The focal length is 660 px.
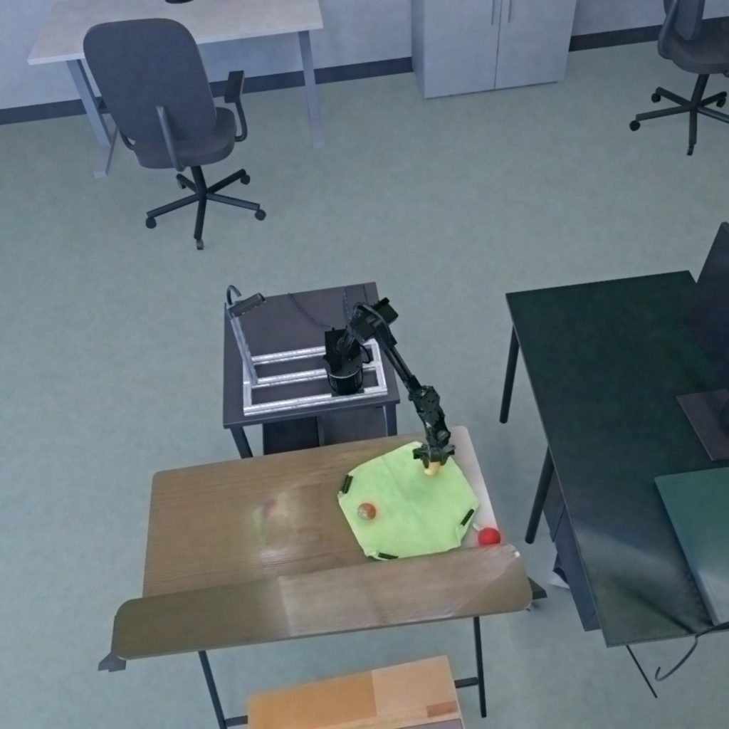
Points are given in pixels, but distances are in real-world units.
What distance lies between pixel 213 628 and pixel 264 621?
0.099 meters

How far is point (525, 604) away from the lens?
1267mm

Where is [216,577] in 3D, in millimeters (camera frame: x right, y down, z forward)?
(-331, 474, 1481)

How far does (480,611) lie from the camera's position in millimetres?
1264

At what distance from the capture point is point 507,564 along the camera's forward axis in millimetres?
1322

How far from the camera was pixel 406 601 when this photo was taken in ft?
4.222

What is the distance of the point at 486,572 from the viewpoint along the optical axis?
1.313m

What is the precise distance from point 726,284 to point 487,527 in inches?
32.56

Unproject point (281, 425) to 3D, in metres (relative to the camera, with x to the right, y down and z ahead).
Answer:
(-0.255, 0.187, 2.042)

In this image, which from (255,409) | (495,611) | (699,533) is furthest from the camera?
(255,409)

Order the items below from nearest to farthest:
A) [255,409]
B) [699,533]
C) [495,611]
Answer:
[495,611], [699,533], [255,409]

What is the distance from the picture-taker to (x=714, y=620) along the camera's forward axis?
4.602 ft

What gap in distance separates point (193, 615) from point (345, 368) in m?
0.676

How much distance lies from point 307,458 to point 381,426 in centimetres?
77.9

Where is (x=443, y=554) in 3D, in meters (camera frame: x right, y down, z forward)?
(0.161, 0.386, 1.343)

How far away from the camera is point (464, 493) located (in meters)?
1.574

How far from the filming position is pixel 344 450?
167.8cm

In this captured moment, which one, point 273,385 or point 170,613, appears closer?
point 170,613

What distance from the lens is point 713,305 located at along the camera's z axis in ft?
5.460

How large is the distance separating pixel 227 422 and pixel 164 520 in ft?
0.961

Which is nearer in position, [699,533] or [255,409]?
[699,533]

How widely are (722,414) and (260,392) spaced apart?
1223 millimetres

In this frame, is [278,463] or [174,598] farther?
[278,463]
